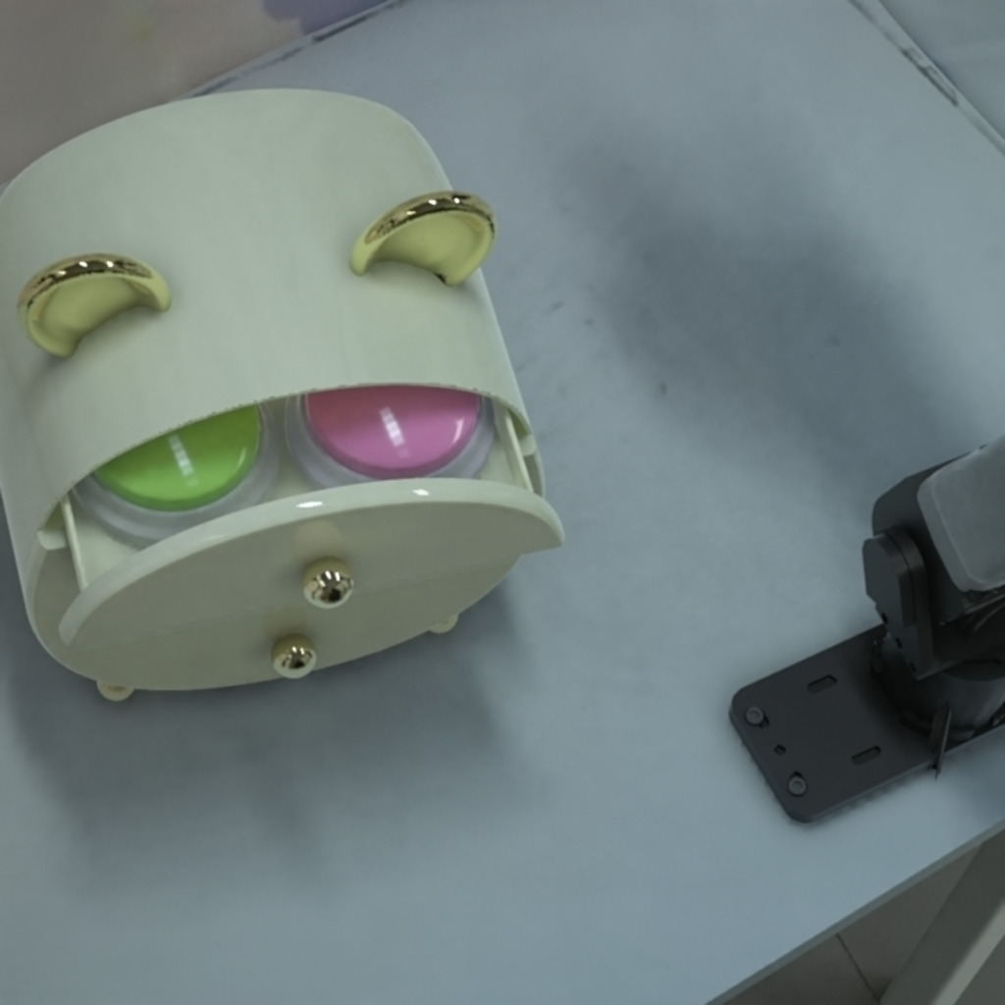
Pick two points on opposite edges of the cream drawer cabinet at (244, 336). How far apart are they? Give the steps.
Real span ~ 26.3 cm
Endpoints: (193, 98), (316, 669)
Apparent span = sqrt((316 - 193)**2 + (669 - 98)**2) = 584 px
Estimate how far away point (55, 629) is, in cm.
116.5
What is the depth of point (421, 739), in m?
1.273
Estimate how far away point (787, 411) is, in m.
1.374
